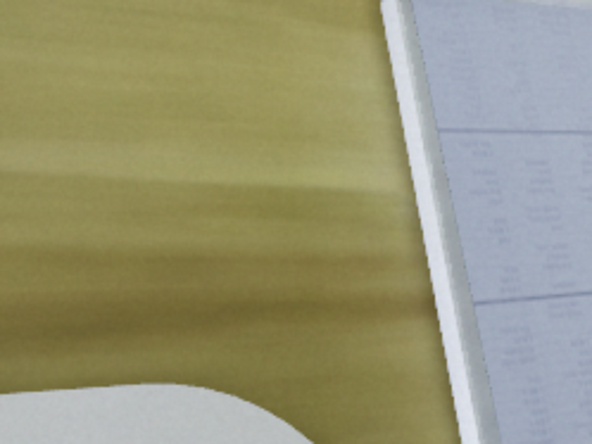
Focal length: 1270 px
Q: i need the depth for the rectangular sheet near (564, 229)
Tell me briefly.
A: That's 469 mm.
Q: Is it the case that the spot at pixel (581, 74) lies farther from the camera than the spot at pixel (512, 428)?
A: Yes
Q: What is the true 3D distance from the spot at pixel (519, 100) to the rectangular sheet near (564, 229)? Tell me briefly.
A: It's about 52 mm.
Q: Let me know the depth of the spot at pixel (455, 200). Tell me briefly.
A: 447 mm, roughly.
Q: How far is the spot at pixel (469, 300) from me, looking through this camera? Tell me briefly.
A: Looks like 439 mm.
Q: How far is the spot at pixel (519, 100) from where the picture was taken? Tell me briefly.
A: Maybe 476 mm.
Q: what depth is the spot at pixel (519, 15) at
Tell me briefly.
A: Roughly 489 mm.
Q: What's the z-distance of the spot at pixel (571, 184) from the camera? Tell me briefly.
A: About 477 mm from the camera.
